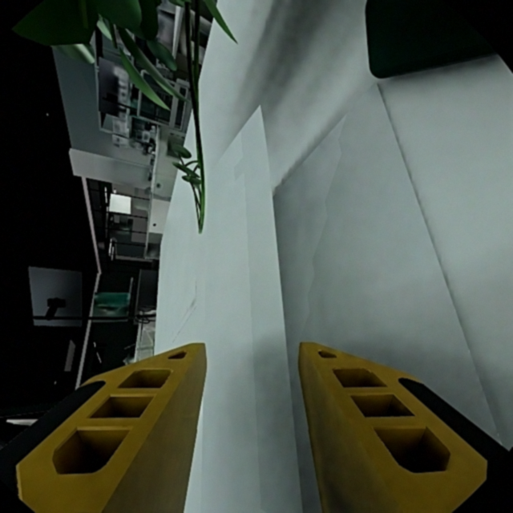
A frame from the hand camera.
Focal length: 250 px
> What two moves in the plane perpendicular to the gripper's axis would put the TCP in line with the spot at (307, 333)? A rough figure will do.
The alignment correction needed for the spot at (307, 333) in the gripper frame is 4 centimeters to the right and 4 centimeters down.
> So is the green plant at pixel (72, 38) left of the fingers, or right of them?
Should be left.
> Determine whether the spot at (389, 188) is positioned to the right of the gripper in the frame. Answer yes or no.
yes
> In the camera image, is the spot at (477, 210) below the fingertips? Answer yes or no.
No.
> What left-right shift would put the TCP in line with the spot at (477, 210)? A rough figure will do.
From here, 8 centimeters to the right.
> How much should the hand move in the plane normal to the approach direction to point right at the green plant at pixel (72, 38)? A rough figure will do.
Move the gripper 8 centimeters to the left and 12 centimeters up.
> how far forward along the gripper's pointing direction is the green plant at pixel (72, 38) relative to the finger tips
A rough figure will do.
8 centimeters more.
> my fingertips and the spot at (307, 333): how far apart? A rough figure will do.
Something like 7 centimeters.
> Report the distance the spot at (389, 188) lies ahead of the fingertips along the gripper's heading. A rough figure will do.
Approximately 4 centimeters.
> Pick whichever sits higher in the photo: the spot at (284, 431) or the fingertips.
The fingertips are higher in the photo.
